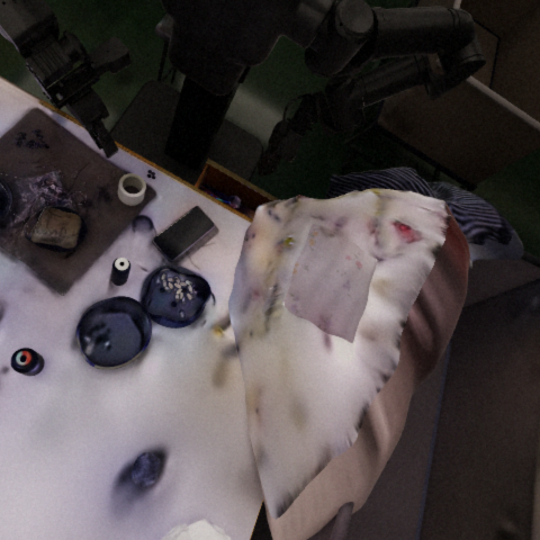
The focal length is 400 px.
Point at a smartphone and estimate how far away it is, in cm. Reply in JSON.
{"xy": [171, 246], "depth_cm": 97.9}
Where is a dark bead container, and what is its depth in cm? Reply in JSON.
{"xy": [170, 315], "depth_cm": 93.9}
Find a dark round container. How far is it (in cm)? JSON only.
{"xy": [118, 336], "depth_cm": 88.9}
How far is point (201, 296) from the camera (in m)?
0.978
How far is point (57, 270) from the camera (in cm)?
89.2
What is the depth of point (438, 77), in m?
0.891
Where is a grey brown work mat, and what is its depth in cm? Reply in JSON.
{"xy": [89, 167], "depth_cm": 99.1}
